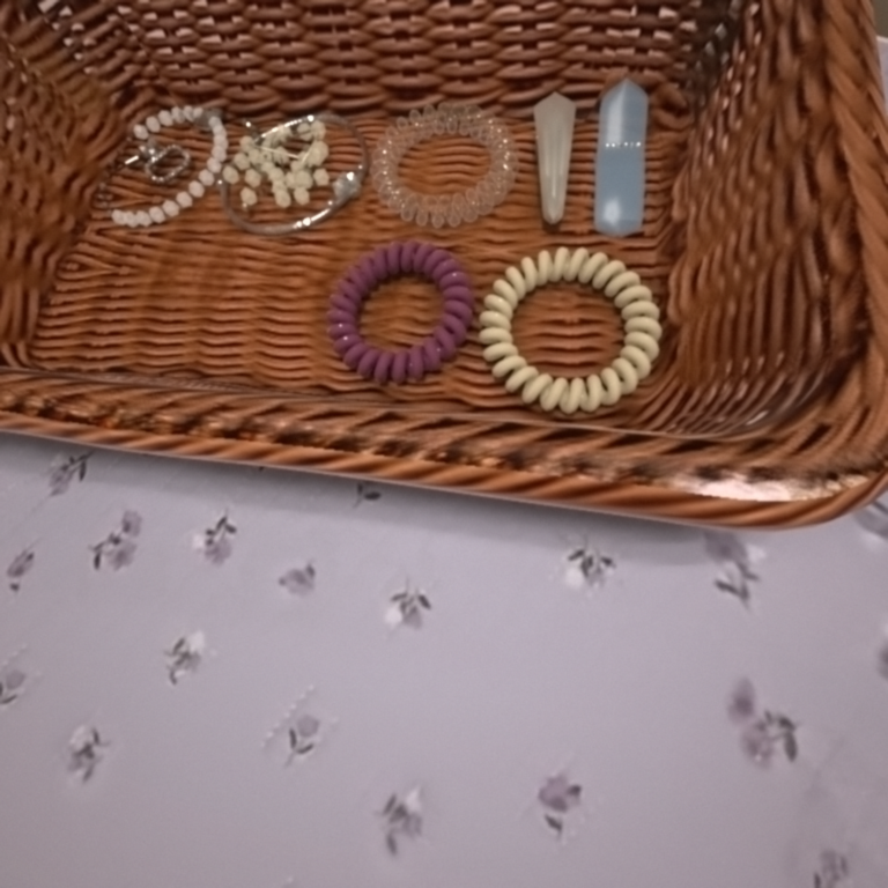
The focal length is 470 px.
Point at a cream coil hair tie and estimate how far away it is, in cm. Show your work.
Pixel: (578, 390)
Edges: (488, 308), (657, 353)
Span in pixels = √((657 - 488)² + (353 - 308)²) = 175 px
Physical span ≈ 5.4 cm
Distance from the camera = focal length · physical span / span in pixels = 470 · 5.4 / 175 = 14.5 cm
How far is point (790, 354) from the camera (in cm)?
10.1
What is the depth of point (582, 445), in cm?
8.2
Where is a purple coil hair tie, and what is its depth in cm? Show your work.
Pixel: (448, 280)
Edges: (334, 347), (466, 276)
Span in pixels = √((466 - 334)² + (347 - 276)²) = 150 px
Physical span ≈ 4.8 cm
Distance from the camera = focal length · physical span / span in pixels = 470 · 4.8 / 150 = 15.0 cm
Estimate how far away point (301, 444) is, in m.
0.092
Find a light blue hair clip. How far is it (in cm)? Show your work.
Pixel: (614, 145)
Edges: (616, 235), (622, 80)
Span in pixels = √((622 - 616)² + (235 - 80)²) = 155 px
Physical span ≈ 5.1 cm
Distance from the camera = focal length · physical span / span in pixels = 470 · 5.1 / 155 = 15.5 cm
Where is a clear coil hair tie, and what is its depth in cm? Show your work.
Pixel: (398, 191)
Edges: (372, 164), (519, 164)
Span in pixels = 519 - 372 = 147 px
Physical span ≈ 5.4 cm
Distance from the camera = focal length · physical span / span in pixels = 470 · 5.4 / 147 = 17.3 cm
